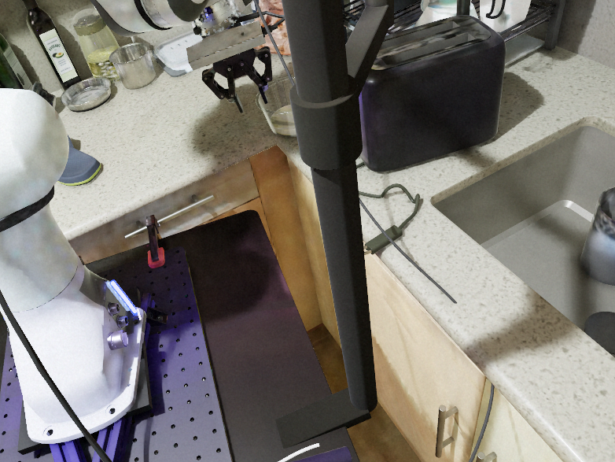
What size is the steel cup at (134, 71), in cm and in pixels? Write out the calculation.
Real size ≈ 12.4 cm
Edges: (126, 45), (140, 88)
Size in the image = √((140 − 126)² + (88 − 45)²) = 45 px
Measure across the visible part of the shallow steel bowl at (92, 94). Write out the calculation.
Real size ≈ 12.5 cm
Edges: (62, 103), (110, 87)
Size in the image = √((110 − 62)² + (103 − 87)²) = 51 px
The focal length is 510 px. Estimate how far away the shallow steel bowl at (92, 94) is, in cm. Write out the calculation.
Depth = focal length × real size / size in the image = 510 × 12.5 / 51 = 125.0 cm
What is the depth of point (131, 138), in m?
1.160
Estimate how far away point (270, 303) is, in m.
0.772
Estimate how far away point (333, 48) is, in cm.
29.1
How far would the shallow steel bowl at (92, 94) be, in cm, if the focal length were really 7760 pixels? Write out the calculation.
Depth = focal length × real size / size in the image = 7760 × 12.5 / 51 = 1902.0 cm
